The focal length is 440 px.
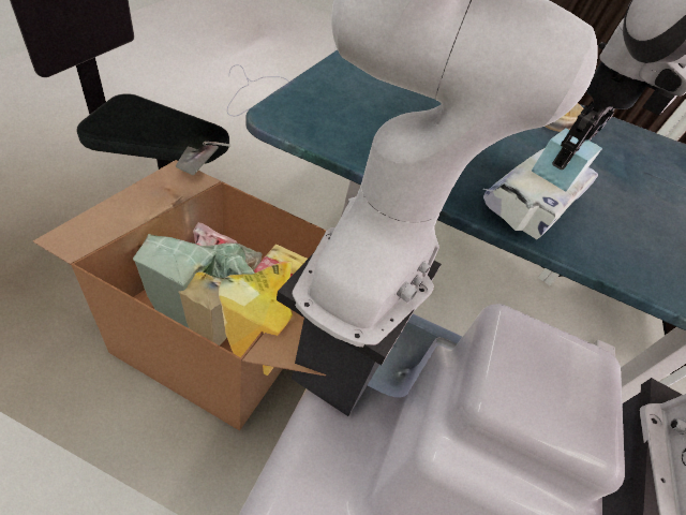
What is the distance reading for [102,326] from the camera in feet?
3.75

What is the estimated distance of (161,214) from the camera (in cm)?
111.9

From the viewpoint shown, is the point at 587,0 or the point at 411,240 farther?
the point at 587,0

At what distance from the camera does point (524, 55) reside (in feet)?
1.22

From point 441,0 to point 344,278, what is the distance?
0.32 metres

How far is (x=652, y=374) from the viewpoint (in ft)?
4.15

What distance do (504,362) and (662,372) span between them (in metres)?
0.99

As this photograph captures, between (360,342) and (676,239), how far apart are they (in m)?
0.74

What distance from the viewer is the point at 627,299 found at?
76.3 cm

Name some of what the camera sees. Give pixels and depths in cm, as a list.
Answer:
- chair (151,124): 129.4 cm
- light blue cube block (568,179): 75.2 cm

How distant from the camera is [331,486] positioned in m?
0.79

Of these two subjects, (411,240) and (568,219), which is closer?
(411,240)

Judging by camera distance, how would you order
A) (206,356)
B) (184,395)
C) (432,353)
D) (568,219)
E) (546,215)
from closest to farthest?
(546,215) → (432,353) → (568,219) → (206,356) → (184,395)

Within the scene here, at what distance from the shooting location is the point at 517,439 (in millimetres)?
518

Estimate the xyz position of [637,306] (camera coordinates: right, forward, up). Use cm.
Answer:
(51.6, 76.3, -8.6)

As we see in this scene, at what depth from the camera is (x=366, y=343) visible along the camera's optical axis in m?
0.56

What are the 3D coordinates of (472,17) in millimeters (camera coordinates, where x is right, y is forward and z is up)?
(111, 373, 205)

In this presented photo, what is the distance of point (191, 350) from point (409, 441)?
0.56m
